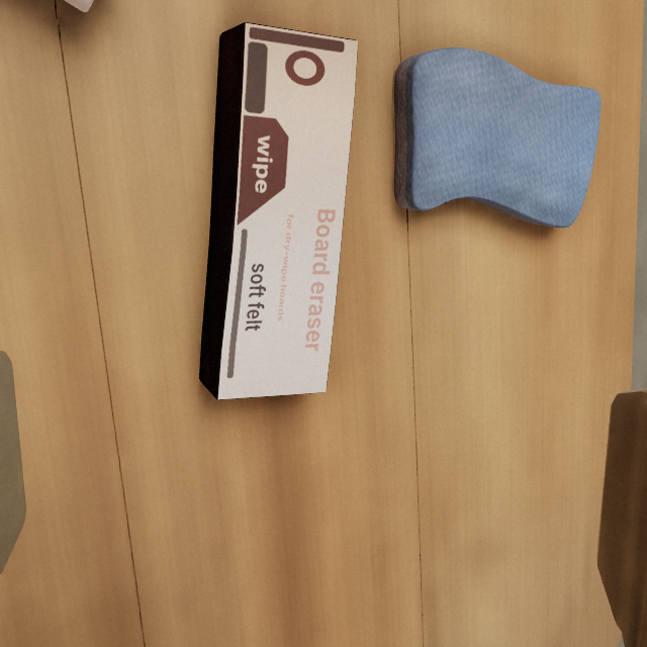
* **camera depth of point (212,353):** 0.328 metres
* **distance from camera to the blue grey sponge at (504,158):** 0.366 metres
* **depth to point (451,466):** 0.417 metres
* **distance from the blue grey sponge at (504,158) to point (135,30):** 0.179 metres
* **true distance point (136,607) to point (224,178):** 0.207 metres
